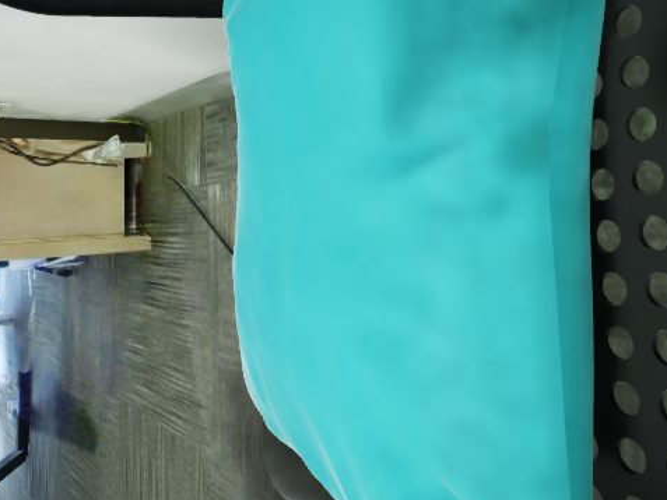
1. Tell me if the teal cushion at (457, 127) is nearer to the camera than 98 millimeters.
no
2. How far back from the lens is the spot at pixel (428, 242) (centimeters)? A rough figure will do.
Around 22 centimeters.
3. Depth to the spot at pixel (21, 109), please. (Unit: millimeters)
Somewhere near 1594 millimeters.
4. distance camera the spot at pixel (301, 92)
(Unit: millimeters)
288 millimeters, roughly.
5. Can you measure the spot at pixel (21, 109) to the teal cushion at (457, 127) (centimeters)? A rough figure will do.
About 163 centimeters, straight-line.
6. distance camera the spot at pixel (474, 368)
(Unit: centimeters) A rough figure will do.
The camera is 22 centimeters from the spot at pixel (474, 368).
